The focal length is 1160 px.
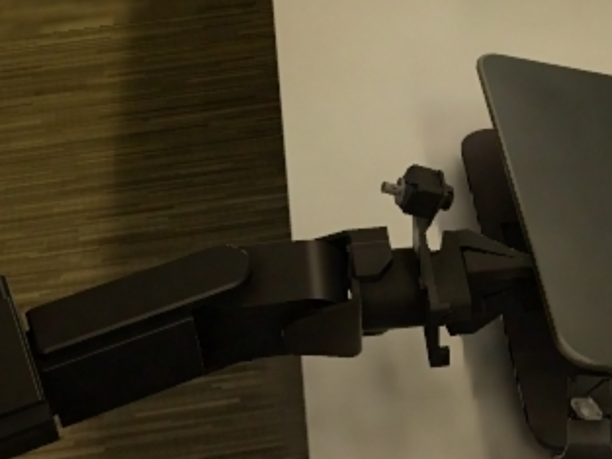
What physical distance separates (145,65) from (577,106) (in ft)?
5.92

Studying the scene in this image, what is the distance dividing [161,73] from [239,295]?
74.32 inches

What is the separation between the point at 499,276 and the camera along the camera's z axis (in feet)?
2.64

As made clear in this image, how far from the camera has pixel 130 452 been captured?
6.242 ft

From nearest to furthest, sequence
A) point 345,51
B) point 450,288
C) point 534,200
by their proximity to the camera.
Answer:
point 450,288 → point 534,200 → point 345,51

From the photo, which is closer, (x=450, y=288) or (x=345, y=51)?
(x=450, y=288)

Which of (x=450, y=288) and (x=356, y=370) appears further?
(x=356, y=370)

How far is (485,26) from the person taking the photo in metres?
1.20

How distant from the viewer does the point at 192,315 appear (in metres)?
0.81

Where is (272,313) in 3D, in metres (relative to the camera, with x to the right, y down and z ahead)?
(-0.022, 0.056, 0.798)

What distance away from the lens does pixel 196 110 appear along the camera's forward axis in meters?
2.51

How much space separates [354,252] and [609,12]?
0.54m

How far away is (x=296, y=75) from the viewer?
1.18 m

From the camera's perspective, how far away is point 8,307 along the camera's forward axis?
77.3 cm

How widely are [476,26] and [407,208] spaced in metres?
0.50

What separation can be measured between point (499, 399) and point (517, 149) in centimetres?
19.3

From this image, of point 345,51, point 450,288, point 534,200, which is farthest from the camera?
point 345,51

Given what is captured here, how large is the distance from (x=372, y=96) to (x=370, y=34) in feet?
0.35

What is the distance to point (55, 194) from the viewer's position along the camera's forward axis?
2370mm

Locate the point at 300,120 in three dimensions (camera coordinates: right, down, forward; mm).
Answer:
(-6, -106, 1126)

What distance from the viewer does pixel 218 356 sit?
82.7 cm

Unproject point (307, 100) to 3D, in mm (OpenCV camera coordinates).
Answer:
(2, -127, 1146)

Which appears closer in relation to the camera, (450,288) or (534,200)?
(450,288)
